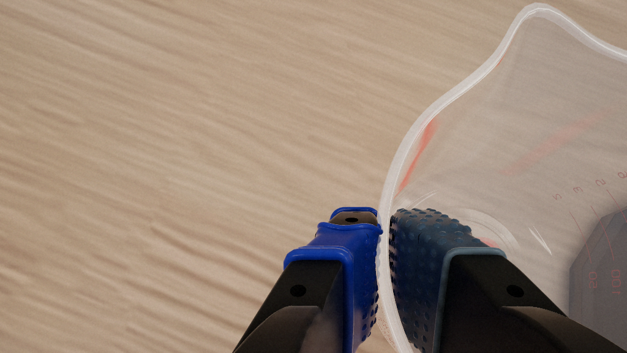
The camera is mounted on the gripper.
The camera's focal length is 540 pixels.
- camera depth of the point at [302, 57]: 9 in
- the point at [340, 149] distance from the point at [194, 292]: 3 in
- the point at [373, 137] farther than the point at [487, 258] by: 5 in
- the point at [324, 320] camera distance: 3 in
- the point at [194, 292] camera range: 8 in
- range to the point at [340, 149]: 9 in
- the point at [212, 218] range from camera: 8 in
